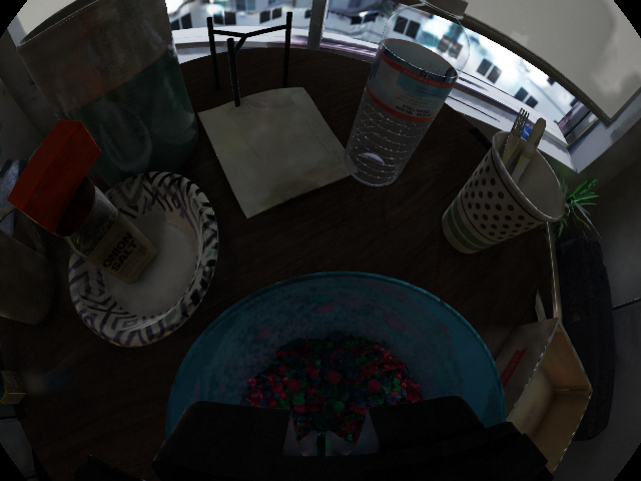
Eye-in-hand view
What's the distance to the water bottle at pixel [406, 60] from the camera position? Around 5.3 inches.
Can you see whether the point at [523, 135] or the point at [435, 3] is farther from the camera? Farther: the point at [523, 135]
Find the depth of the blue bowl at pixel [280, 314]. It's about 5.4 inches away.
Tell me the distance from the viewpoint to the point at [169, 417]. About 3.6 inches from the camera.
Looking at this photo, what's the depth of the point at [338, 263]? Depth: 9.0 inches.
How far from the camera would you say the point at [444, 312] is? Approximately 4.8 inches.
